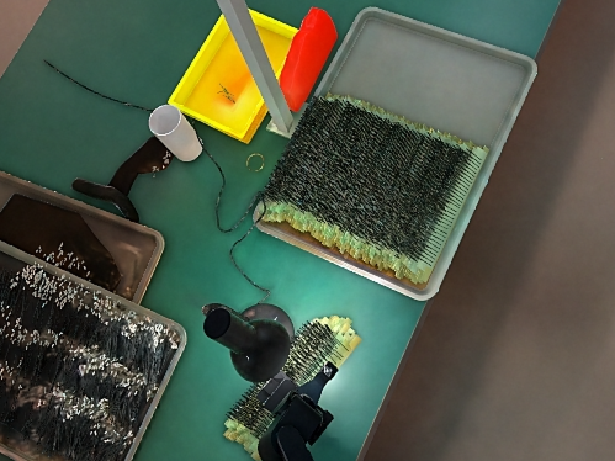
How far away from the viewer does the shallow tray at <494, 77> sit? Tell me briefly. 1.45 metres, roughly.
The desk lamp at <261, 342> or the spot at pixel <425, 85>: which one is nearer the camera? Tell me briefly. The desk lamp at <261, 342>, by the look of it.
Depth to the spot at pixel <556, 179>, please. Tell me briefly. 2.12 metres from the camera.
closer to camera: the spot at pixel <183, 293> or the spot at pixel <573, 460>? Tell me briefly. The closer one is the spot at pixel <183, 293>.
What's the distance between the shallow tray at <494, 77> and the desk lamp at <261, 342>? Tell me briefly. approx 0.82 metres
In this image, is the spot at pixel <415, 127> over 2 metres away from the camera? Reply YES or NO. NO.
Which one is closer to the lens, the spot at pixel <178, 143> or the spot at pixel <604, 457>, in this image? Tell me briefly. The spot at pixel <178, 143>.
